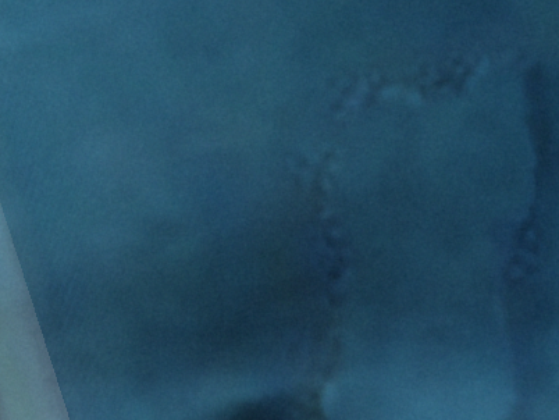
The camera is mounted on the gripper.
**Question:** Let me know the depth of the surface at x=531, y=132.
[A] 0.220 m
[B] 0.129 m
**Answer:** [A]

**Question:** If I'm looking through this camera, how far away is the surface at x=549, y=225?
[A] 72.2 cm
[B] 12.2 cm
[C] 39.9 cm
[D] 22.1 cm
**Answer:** [D]

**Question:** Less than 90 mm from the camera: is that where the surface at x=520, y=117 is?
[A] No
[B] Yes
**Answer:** [A]

